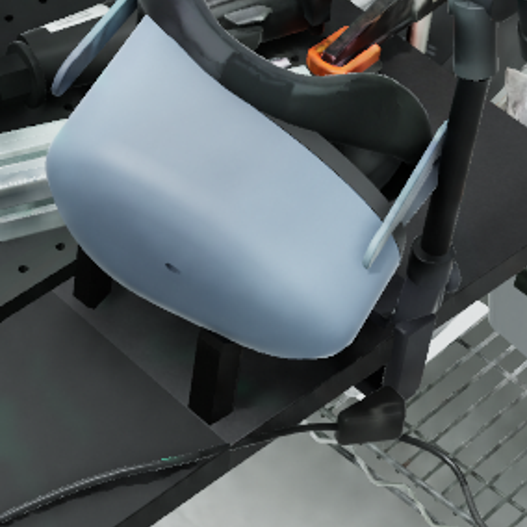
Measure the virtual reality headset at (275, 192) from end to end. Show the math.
Real span ≈ 19.3 cm
Edges: (54, 81), (402, 256)
Span in pixels = sqrt((402 - 54)^2 + (256 - 81)^2) = 390 px
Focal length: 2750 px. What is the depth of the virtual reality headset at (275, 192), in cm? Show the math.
Distance from the camera = focal length * real span / span in pixels = 2750 * 19.3 / 390 = 136.1 cm
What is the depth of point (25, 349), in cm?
138.9
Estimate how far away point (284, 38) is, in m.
1.587
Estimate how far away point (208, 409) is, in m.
1.368
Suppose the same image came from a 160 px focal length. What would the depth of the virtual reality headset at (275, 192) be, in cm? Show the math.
Distance from the camera = focal length * real span / span in pixels = 160 * 19.3 / 390 = 7.9 cm
